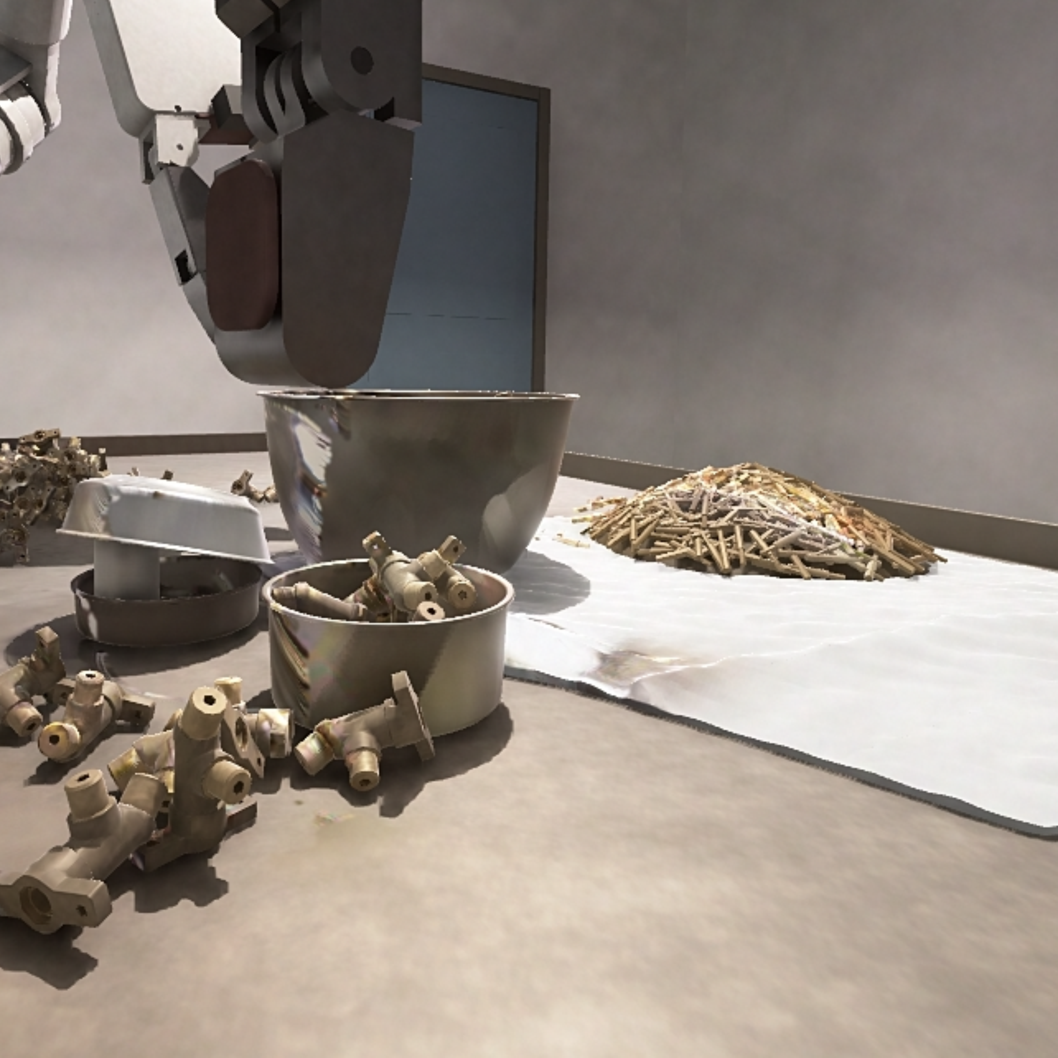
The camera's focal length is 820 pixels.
How long is it, the deep metal cover? 9.1cm
distance from camera to the deep metal cover? 36.8cm
